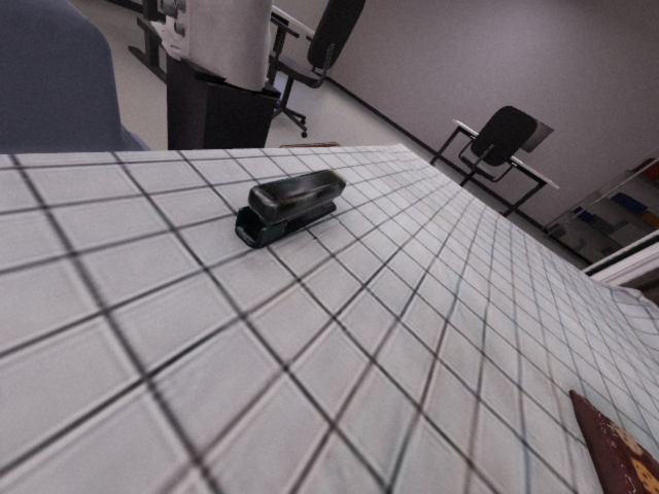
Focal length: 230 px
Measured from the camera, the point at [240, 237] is 16.9 cm away.
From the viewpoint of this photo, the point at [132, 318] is 11.0 cm away.
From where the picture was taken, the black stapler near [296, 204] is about 16.8 cm away.
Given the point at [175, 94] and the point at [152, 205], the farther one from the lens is the point at [175, 94].
